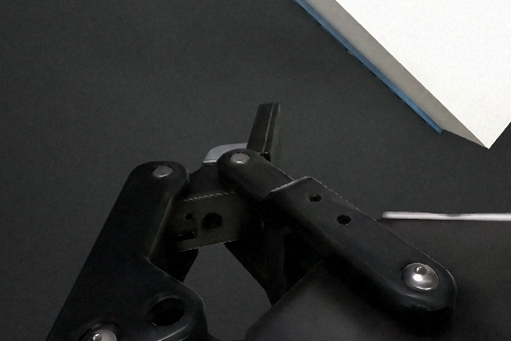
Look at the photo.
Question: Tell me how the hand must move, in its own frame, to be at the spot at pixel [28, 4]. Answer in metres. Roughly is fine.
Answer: Measured from the fingertips in the gripper's frame, the spot at pixel [28, 4] lies 0.16 metres to the left, 0.03 metres up and 0.04 metres forward.

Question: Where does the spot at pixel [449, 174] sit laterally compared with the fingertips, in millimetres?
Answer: Just about 58 millimetres to the right.

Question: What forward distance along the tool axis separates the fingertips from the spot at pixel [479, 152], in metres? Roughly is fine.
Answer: 0.11 metres from the fingertips.

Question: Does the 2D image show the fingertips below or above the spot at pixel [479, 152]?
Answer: The fingertips appear above the spot at pixel [479, 152] in the 2D image.

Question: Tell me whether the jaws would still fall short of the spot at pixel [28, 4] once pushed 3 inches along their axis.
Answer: Nope

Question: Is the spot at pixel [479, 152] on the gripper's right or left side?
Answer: right

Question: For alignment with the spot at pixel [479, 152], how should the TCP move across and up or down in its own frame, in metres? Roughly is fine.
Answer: Go 0.08 metres to the right and 0.07 metres down.

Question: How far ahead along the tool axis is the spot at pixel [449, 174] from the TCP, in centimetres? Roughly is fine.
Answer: Something like 10 centimetres.

